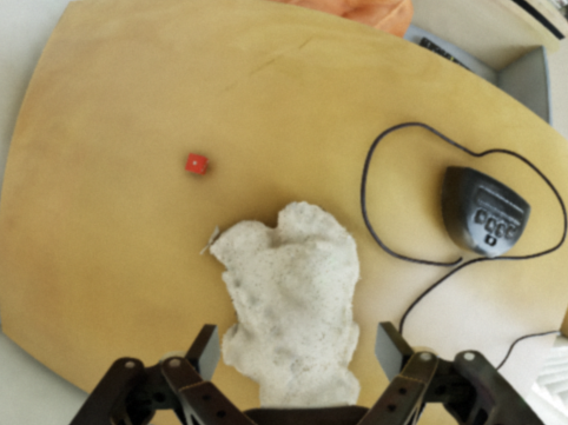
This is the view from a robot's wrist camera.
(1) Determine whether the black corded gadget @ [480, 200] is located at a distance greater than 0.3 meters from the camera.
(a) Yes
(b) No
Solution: (b) No
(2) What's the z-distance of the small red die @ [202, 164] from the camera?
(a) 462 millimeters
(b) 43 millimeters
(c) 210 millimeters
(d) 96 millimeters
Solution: (c) 210 millimeters
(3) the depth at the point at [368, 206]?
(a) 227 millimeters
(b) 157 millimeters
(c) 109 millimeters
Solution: (a) 227 millimeters
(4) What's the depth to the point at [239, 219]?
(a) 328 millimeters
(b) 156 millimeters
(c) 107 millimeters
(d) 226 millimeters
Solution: (d) 226 millimeters
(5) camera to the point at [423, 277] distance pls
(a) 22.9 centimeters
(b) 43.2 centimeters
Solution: (a) 22.9 centimeters
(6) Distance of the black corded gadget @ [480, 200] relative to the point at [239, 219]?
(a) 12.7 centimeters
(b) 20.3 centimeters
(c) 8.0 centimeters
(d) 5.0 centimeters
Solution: (b) 20.3 centimeters
